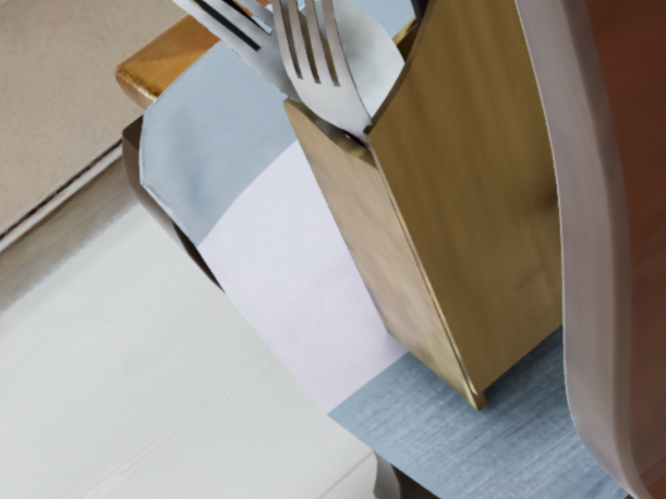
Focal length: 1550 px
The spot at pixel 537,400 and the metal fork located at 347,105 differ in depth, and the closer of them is the metal fork located at 347,105.
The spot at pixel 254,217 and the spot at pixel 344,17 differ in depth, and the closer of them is the spot at pixel 344,17.
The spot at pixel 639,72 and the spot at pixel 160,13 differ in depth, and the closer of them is the spot at pixel 639,72.
